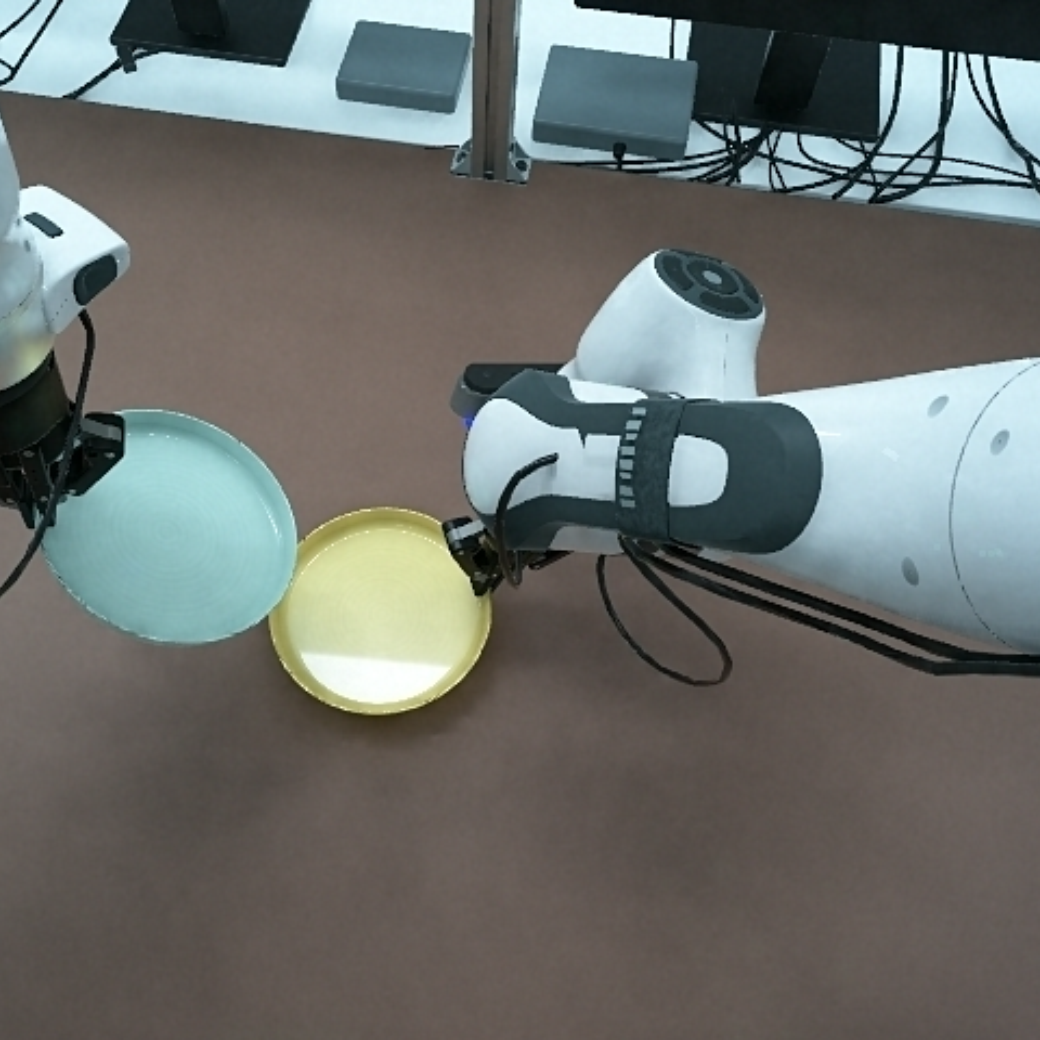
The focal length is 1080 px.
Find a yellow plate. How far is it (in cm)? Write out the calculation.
Position in the image: (399, 607)
Edges: (316, 530), (436, 697)
Size in the image = sqrt((436 - 316)^2 + (697 - 530)^2) = 206 px
Real size ≈ 17.9 cm
Depth = focal length * real size / size in the image = 1080 * 17.9 / 206 = 93.8 cm
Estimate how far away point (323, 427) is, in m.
1.021
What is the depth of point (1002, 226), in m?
1.118
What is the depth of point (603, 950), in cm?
79.9
